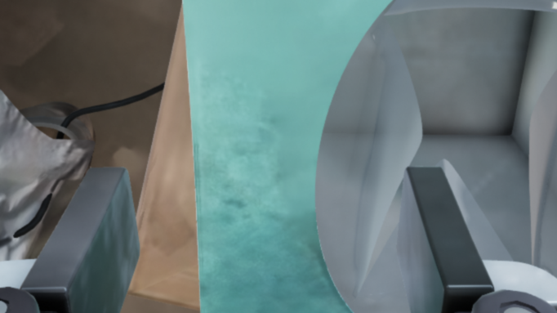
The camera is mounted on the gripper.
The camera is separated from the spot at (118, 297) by 4.4 inches.
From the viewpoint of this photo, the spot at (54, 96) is 36.2 inches away.
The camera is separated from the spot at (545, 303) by 3.1 inches.
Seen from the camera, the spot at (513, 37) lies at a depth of 9.4 inches.
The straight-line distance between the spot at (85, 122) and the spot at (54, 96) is 6.2 inches.
